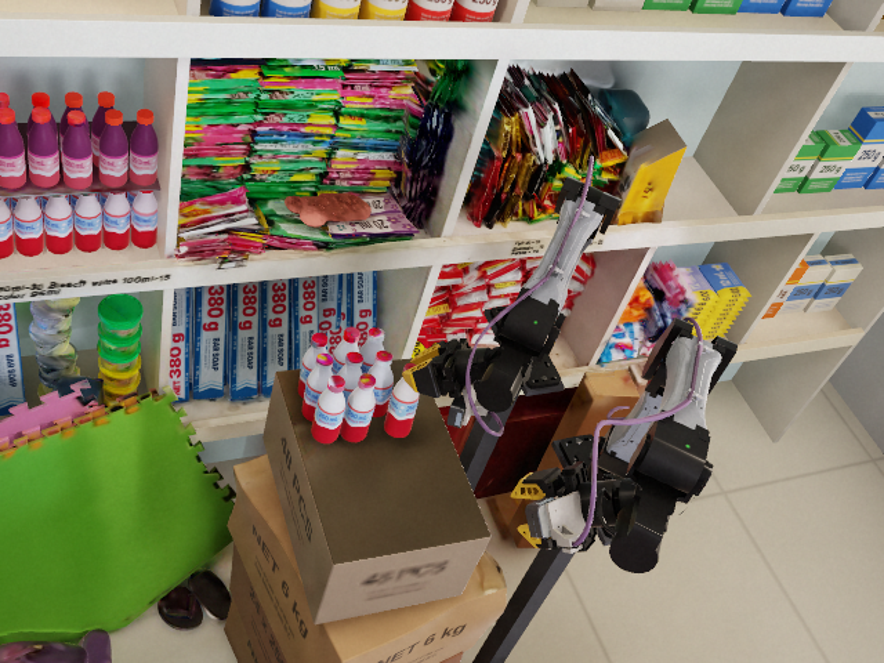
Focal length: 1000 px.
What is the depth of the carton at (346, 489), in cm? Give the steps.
True size ~ 32.3 cm
Opposite edges: (282, 507), (459, 458)
Size in the image = sqrt((459 - 282)**2 + (507 - 458)**2) = 184 px
Depth = focal length * true size / size in the image = 1000 * 32.3 / 184 = 175.5 cm
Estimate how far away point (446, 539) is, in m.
1.59
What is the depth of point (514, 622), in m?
2.03
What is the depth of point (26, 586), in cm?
215.0
